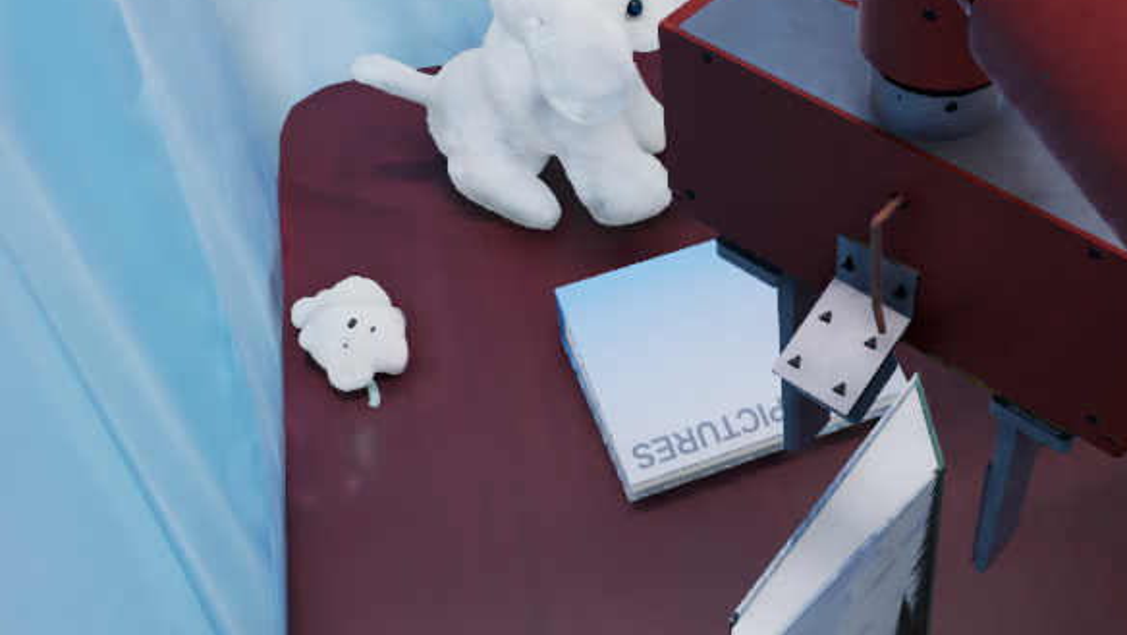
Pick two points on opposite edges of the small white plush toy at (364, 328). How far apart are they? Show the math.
Real size ~ 5.1 cm
Endpoints: (322, 368), (391, 304)
Size in the image = sqrt((391 - 322)**2 + (368 - 304)**2) = 94 px
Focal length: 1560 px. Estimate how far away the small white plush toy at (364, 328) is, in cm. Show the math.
Depth = focal length * real size / size in the image = 1560 * 5.1 / 94 = 84.6 cm
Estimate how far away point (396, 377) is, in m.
0.855
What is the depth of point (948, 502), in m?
0.783
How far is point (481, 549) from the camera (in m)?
0.773
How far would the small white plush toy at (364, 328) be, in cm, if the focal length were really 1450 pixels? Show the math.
Depth = focal length * real size / size in the image = 1450 * 5.1 / 94 = 78.7 cm
